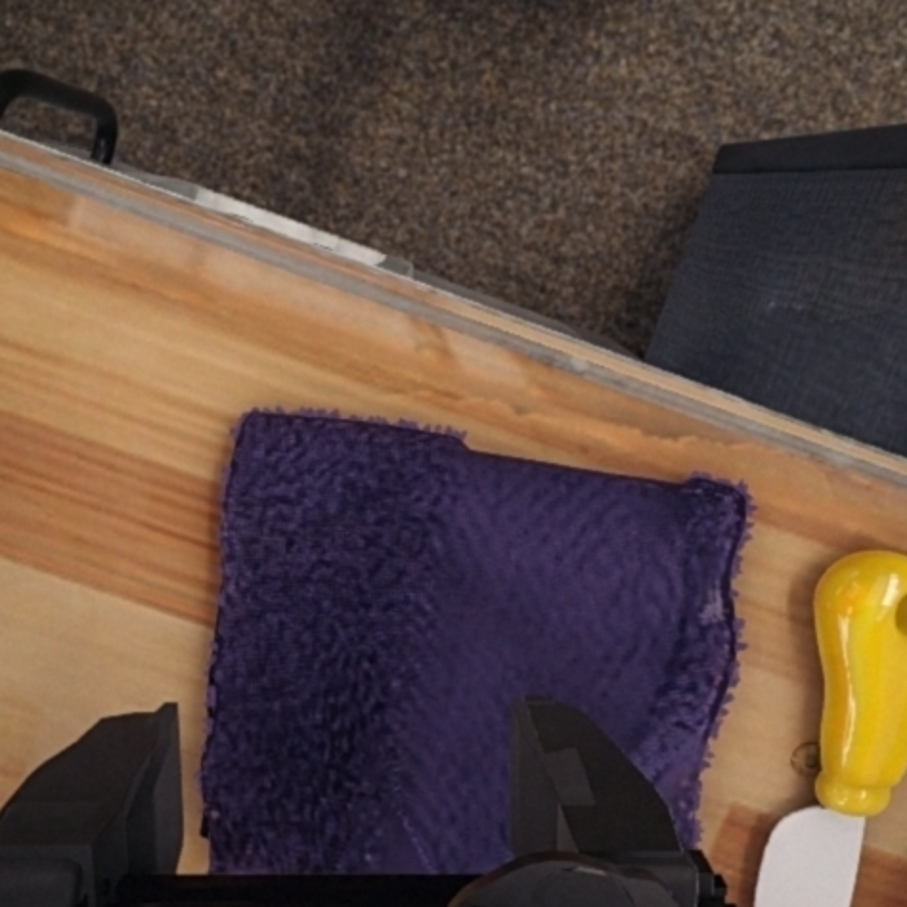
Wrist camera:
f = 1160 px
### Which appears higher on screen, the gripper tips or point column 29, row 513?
Point column 29, row 513

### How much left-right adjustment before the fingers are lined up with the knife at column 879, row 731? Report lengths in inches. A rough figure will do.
right: 4

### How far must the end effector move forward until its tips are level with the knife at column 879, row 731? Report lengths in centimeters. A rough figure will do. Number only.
5

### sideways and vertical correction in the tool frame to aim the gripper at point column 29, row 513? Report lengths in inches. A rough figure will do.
left: 3 / up: 1

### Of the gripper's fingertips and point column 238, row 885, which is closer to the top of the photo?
The gripper's fingertips

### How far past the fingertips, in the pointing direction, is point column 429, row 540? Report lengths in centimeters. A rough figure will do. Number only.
5

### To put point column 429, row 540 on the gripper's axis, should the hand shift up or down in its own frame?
up

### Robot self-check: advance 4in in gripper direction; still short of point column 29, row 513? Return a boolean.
False

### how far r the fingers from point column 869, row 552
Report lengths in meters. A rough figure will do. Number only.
0.12

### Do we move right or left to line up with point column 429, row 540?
right

